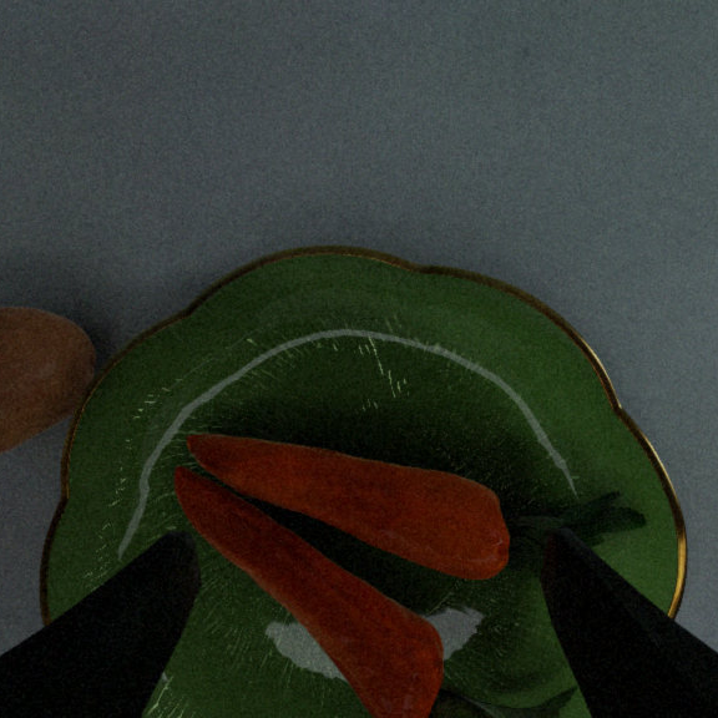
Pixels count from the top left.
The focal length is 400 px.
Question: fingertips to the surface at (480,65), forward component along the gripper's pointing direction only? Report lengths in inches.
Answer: 4.8 in

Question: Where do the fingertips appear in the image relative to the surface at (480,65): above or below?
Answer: below

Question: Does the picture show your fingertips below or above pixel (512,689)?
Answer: above

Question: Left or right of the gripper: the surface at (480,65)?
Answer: right

